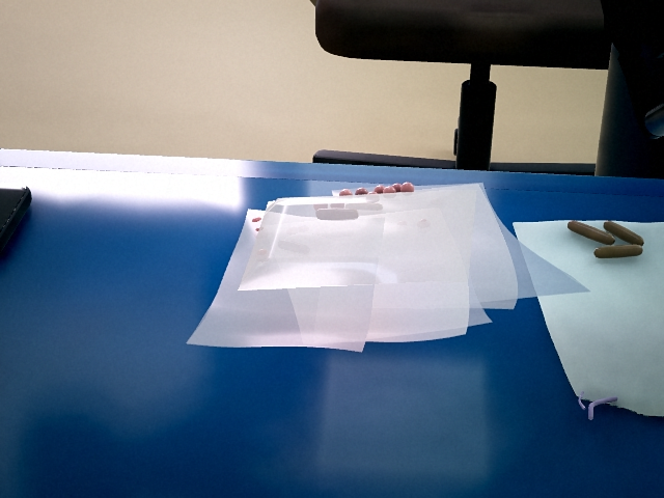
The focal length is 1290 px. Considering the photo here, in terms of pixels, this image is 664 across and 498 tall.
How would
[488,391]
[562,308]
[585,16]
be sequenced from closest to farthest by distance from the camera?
[488,391]
[562,308]
[585,16]

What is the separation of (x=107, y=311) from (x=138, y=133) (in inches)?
75.06

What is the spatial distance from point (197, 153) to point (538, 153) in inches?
24.37

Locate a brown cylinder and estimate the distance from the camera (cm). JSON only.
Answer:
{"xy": [609, 225], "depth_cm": 57.0}

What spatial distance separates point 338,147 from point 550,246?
1.795 metres

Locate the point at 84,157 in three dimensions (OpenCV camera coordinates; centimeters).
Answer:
(-12.2, -4.5, 63.6)

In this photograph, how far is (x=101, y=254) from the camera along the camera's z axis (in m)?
0.555

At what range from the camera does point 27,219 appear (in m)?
0.581

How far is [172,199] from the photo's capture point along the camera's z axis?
0.599 metres

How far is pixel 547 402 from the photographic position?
0.468m

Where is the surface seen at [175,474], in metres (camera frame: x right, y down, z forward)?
(-0.052, 0.075, 0.430)

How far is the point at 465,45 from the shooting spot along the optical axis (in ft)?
5.469

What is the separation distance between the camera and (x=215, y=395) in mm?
468

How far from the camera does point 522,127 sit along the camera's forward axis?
96.03 inches

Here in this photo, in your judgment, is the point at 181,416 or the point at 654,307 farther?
the point at 654,307

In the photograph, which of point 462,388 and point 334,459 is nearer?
point 334,459

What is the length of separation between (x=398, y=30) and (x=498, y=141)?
755 mm

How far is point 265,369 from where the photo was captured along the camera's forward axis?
1.584 feet

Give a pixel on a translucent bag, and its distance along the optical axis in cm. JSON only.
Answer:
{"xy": [297, 245], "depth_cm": 52.5}
